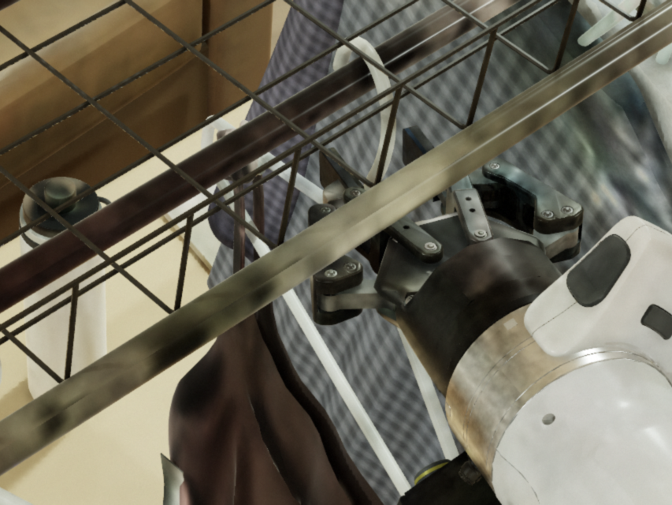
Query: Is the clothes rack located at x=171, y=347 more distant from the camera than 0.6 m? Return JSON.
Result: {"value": true}
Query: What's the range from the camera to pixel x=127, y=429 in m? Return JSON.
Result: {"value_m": 2.25}
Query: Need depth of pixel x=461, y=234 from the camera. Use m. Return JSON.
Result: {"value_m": 1.10}
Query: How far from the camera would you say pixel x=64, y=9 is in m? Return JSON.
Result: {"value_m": 2.67}
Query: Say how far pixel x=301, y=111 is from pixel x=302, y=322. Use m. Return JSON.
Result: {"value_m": 0.24}
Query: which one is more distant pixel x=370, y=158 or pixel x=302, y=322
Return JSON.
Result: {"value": "pixel x=370, y=158"}
